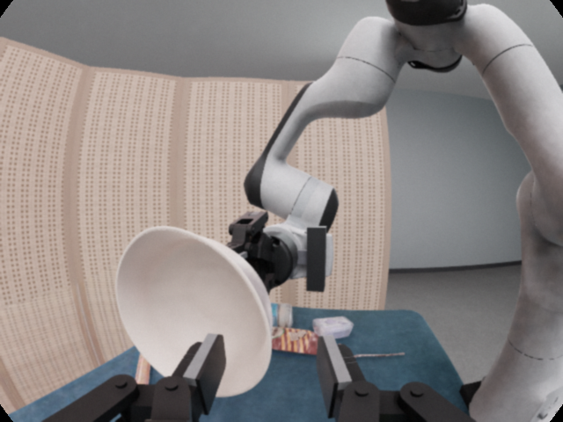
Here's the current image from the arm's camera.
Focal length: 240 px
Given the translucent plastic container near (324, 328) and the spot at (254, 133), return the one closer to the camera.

The translucent plastic container near (324, 328) is closest.

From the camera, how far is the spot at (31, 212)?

I'd say 20.2in.

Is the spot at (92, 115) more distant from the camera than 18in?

yes

